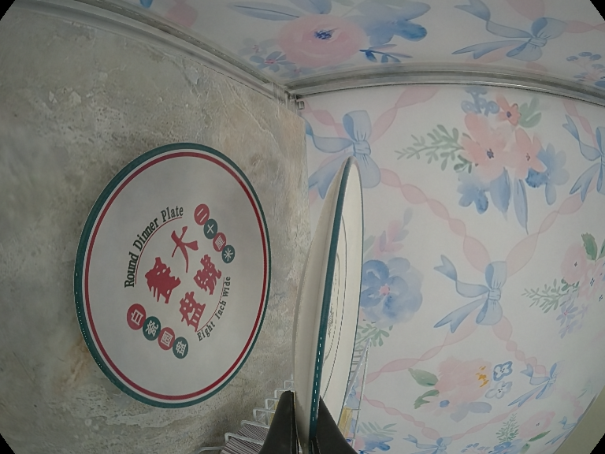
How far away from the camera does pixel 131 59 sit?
0.12m

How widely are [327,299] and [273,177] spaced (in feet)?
0.91

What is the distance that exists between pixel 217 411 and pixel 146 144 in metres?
0.26

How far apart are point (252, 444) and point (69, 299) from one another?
20.3cm

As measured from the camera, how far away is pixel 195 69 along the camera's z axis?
0.586ft

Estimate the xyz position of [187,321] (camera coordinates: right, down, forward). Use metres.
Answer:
(-0.090, 0.073, 0.174)

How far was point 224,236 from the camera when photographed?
22.0 centimetres

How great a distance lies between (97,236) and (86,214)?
0.03 meters

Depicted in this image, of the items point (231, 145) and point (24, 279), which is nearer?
point (24, 279)

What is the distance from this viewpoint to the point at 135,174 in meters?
0.12

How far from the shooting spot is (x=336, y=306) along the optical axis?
170mm

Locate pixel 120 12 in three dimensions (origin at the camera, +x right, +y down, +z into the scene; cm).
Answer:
(-16.6, -19.6, 12.6)

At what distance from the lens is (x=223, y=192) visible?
0.21m

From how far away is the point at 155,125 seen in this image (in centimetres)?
15.1

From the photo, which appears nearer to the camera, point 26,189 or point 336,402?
point 26,189

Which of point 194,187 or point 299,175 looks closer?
point 194,187

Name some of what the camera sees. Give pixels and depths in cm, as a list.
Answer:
- white wire dish rack (350, 383): 24.5 cm
- large white plate (203, 279): 19.5 cm

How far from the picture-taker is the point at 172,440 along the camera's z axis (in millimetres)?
141
